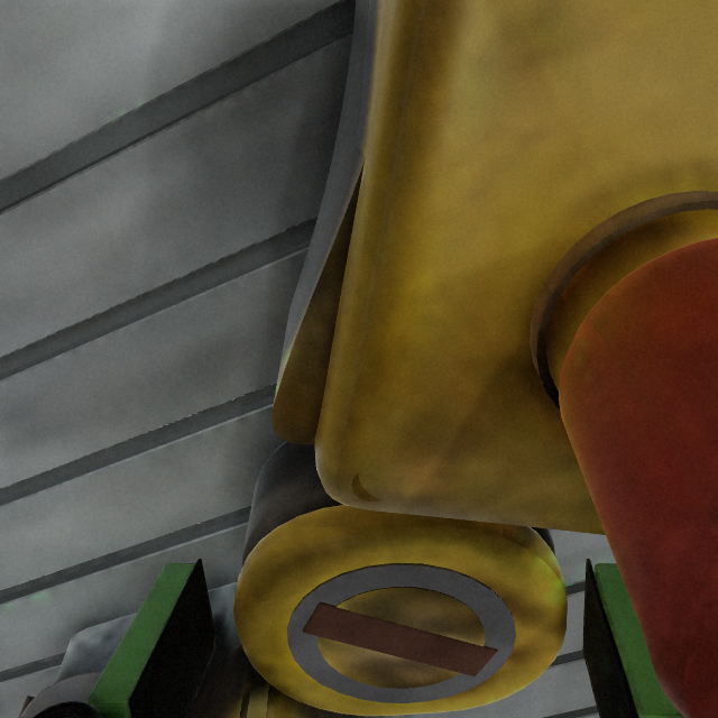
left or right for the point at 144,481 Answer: Left, no doubt.
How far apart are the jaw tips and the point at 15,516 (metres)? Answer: The point at 15,516 is 0.096 metres away.
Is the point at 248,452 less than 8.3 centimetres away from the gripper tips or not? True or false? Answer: True
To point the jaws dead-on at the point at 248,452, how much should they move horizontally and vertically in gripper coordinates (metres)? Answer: Move the gripper 0.035 metres to the left and 0.021 metres up.
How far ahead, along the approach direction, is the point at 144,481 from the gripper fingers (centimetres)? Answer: 1.3 centimetres or so.
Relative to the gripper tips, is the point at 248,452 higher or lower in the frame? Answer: The point at 248,452 is higher in the frame.
